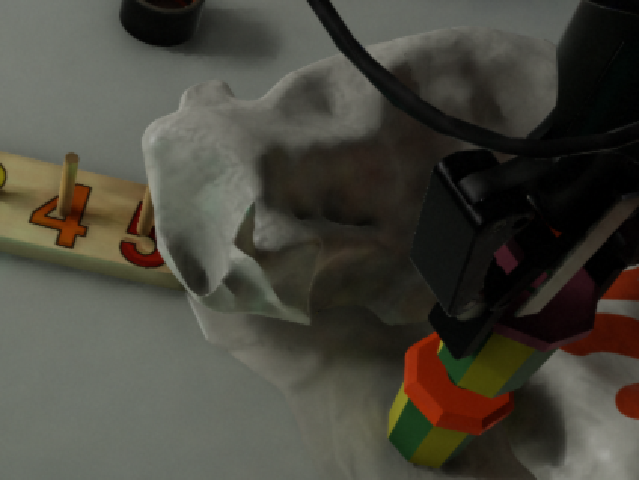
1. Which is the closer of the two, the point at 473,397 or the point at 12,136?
the point at 473,397
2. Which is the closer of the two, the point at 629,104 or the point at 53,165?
the point at 629,104
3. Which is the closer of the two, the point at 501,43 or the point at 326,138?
the point at 326,138
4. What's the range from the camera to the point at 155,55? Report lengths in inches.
29.6 inches
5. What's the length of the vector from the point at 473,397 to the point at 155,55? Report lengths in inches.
11.3 inches
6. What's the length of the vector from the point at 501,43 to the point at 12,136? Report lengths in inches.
10.3 inches
